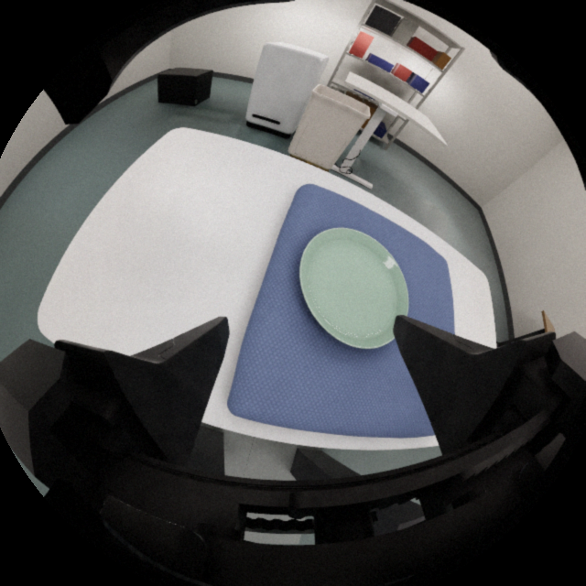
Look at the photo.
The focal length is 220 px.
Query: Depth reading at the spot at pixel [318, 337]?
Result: roughly 11.7 inches
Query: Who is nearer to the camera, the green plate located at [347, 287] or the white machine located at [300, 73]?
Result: the green plate
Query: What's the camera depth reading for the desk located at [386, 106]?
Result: roughly 37.9 inches
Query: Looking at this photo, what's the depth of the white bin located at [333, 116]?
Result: roughly 37.7 inches
